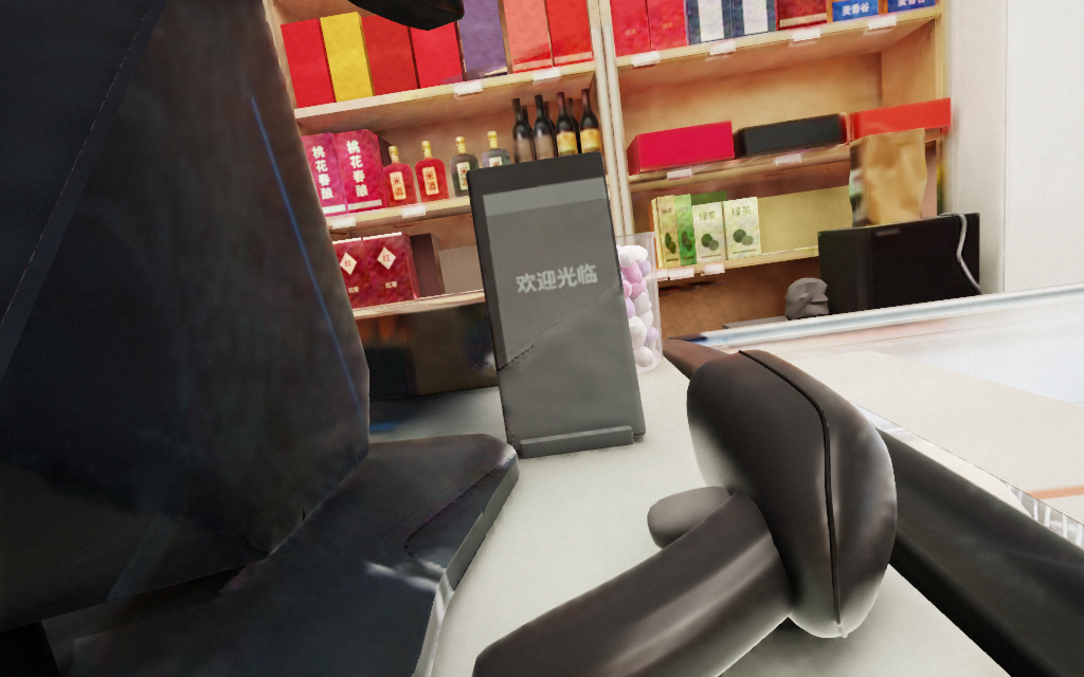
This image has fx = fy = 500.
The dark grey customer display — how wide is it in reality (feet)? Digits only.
0.3
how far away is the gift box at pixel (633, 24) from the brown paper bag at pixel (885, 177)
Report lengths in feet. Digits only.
3.1
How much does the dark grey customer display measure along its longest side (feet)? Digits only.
0.6
